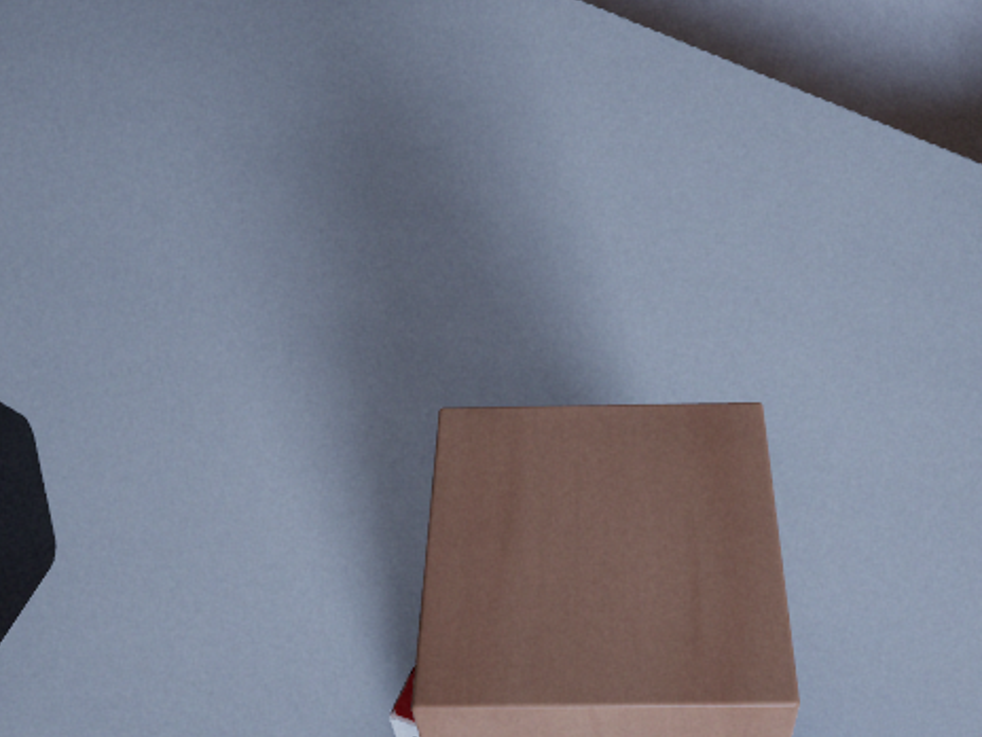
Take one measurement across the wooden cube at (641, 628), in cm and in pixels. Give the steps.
Real size ~ 3.8 cm
Edge pixels: (419, 628), (790, 628)
Size in pixels = 790 - 419 = 371 px
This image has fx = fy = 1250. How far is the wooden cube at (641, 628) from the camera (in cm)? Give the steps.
Distance = focal length * real size / size in pixels = 1250 * 3.8 / 371 = 12.8 cm
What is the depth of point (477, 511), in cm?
13.9
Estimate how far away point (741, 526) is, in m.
0.136
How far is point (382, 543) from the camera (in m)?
0.238
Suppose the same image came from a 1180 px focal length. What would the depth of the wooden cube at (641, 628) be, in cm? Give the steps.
Distance = focal length * real size / size in pixels = 1180 * 3.8 / 371 = 12.1 cm
